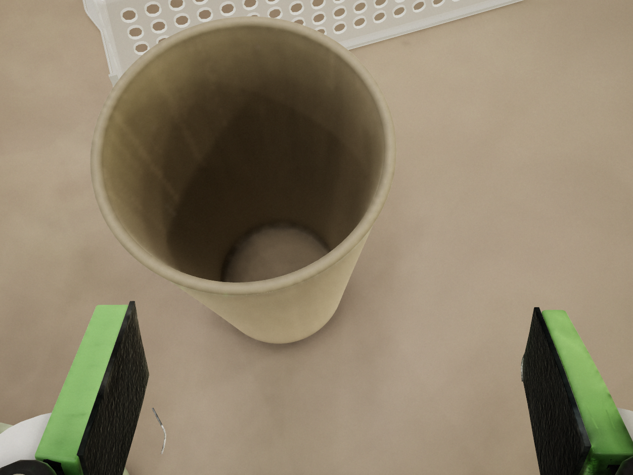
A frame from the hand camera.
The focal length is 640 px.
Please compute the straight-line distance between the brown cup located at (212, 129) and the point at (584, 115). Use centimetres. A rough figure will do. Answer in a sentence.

Between the brown cup located at (212, 129) and the point at (584, 115), the distance is 23 cm.

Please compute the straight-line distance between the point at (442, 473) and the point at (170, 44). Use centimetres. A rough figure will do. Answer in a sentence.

Between the point at (442, 473) and the point at (170, 44), the distance is 23 cm.

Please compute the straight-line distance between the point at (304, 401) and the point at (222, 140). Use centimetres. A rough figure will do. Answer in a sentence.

Between the point at (304, 401) and the point at (222, 140), the distance is 14 cm.

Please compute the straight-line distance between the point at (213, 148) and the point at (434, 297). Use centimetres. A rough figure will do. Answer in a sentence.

Between the point at (213, 148) and the point at (434, 297), the distance is 14 cm.

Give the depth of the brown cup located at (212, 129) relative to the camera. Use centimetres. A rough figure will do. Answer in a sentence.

The brown cup located at (212, 129) sits 24 cm from the camera.

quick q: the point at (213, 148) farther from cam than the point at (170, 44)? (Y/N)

Y

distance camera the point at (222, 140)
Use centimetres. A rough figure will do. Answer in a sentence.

The point at (222, 140) appears at a camera distance of 25 cm.

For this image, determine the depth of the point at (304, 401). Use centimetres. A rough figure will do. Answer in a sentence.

Looking through the camera, the point at (304, 401) is about 31 cm away.

